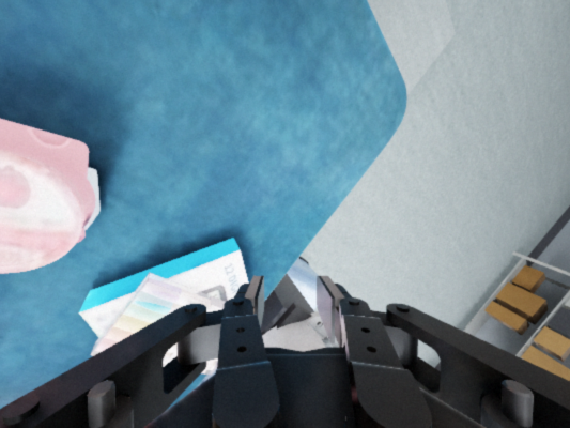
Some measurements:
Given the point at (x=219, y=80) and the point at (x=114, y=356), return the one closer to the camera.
the point at (x=114, y=356)
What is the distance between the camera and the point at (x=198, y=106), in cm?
21.0 cm
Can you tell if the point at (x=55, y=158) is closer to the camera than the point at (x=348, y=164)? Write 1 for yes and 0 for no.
1
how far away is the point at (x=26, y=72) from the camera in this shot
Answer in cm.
15.7 cm
